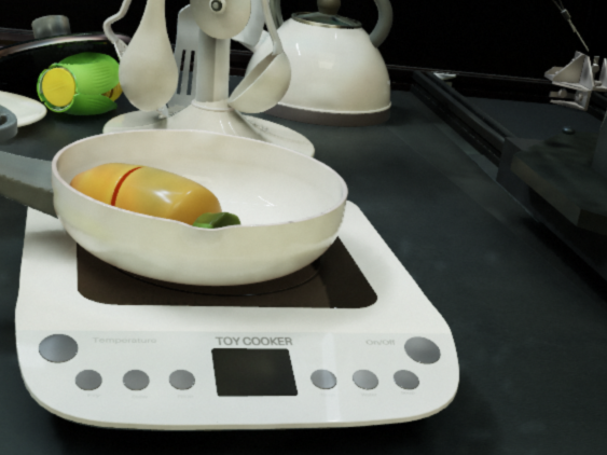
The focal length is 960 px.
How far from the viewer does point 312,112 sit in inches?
28.83

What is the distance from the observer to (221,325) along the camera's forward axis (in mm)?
333

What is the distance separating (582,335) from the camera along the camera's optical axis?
0.440 meters

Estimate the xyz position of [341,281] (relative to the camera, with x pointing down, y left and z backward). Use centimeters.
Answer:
(2.2, -1.5, -38.0)

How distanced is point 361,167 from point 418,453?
0.334m

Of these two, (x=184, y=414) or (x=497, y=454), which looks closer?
(x=184, y=414)

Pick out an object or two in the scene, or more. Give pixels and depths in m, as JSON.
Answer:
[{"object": "white pan", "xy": [279, 234], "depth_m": 0.340}, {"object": "toy serving spoon", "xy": [148, 92], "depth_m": 0.587}, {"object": "toy ladle", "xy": [267, 90], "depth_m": 0.596}, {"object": "toy corn", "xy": [63, 93], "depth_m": 0.645}]

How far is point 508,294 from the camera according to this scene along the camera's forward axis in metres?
0.473

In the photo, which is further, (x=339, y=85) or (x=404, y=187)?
(x=339, y=85)

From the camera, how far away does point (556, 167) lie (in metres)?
0.512

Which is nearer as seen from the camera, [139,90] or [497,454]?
[497,454]

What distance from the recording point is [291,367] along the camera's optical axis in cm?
32.3

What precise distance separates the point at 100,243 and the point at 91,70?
34.2 cm

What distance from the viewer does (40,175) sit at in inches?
14.58

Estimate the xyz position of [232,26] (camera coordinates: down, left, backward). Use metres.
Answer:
(-0.120, 0.043, -0.573)

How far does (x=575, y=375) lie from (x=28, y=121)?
1.236ft

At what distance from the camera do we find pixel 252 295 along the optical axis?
1.174ft

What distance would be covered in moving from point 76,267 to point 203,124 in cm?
25.8
